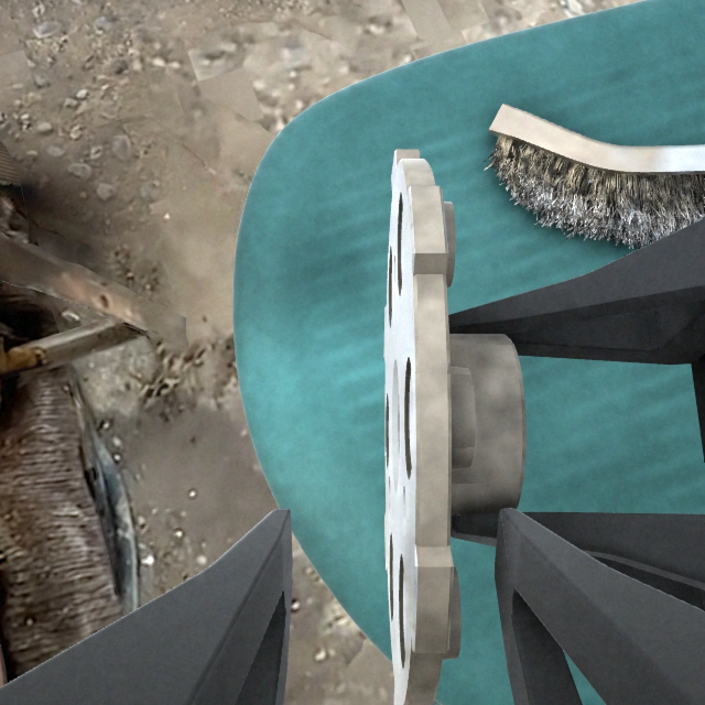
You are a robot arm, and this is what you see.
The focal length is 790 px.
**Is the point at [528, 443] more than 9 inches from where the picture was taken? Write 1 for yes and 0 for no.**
1

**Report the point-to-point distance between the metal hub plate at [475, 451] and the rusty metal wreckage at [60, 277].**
19.9 inches

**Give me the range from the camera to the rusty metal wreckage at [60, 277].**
23.5 inches

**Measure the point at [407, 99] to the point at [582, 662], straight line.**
14.2 inches

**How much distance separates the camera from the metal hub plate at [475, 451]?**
6.4 inches

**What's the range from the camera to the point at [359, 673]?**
27.6 inches

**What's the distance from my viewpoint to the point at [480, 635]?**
13.2 inches

